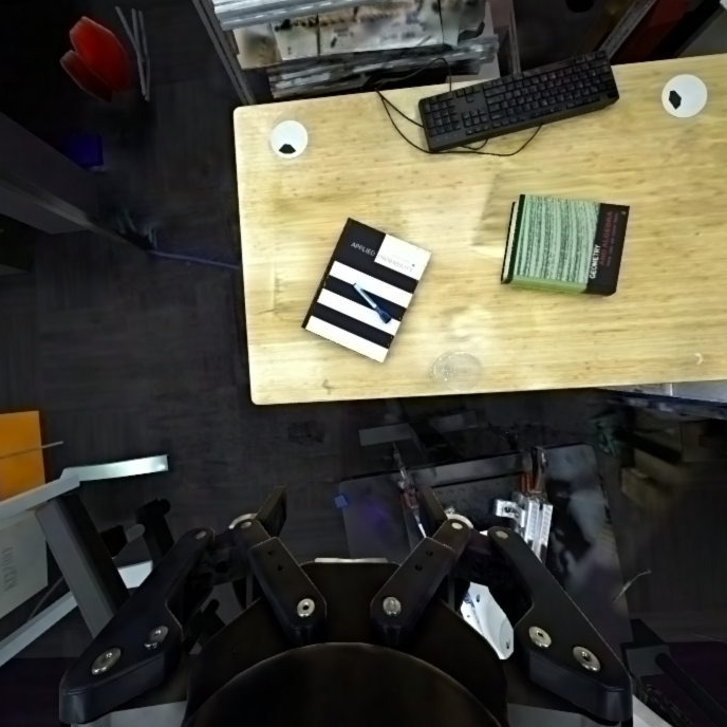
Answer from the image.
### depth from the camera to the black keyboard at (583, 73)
About 58.2 cm from the camera.

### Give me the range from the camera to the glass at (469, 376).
The camera is 53.0 cm from the glass at (469, 376).

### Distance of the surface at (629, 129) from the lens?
The surface at (629, 129) sits about 60.1 cm away.

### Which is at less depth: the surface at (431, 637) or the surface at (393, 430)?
I'd say the surface at (431, 637).

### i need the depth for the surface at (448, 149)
The depth is 60.8 cm.

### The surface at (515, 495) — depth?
Depth: 56.5 cm.

